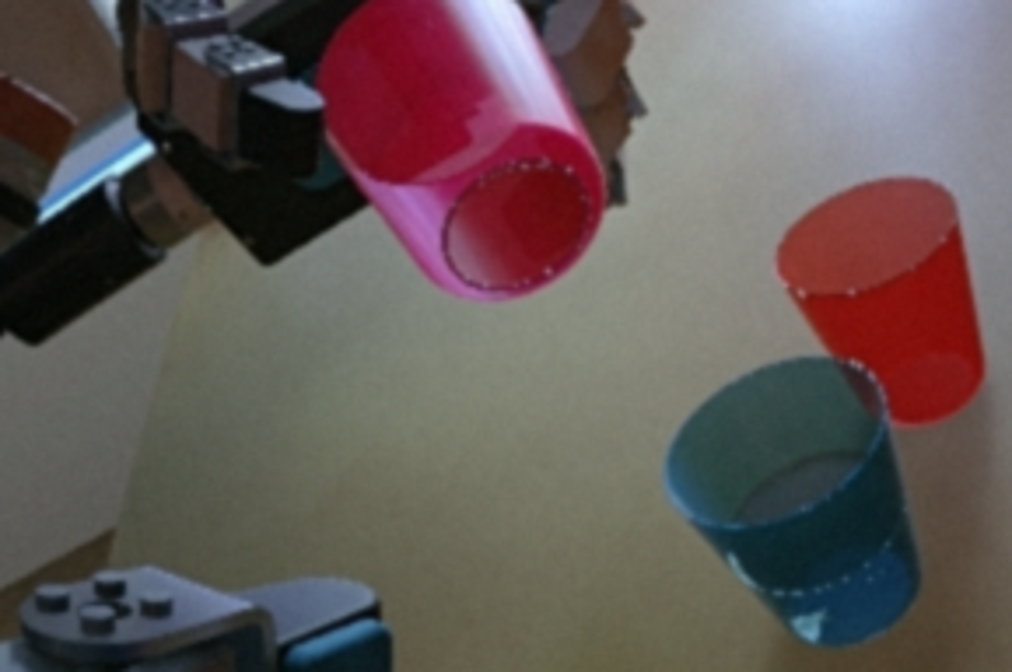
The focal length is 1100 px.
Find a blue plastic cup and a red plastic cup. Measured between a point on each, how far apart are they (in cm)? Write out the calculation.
Blue plastic cup: at (849, 540), depth ≈ 32.8 cm
Red plastic cup: at (919, 288), depth ≈ 39.4 cm
Gap across the image ≈ 8.6 cm
Depth gap = 39.4 - 32.8 = 6.6 cm
Straight-line distance = √(gap across the image² + depth gap²) = √(8.6² + 6.6²) = 10.8 cm
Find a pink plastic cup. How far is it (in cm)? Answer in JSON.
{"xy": [414, 117], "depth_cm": 28.9}
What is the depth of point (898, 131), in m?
0.660
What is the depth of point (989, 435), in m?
0.421
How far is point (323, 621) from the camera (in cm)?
12.4
